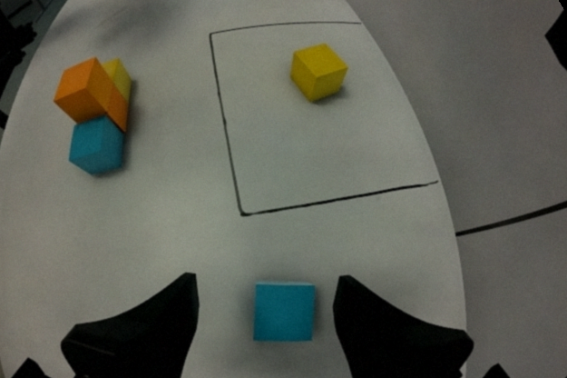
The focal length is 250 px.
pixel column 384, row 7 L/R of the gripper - Right
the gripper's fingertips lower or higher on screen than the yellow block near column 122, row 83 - Lower
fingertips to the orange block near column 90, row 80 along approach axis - 0.080 m
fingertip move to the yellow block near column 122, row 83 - Left 0.159 m, up 0.138 m and forward 0.149 m
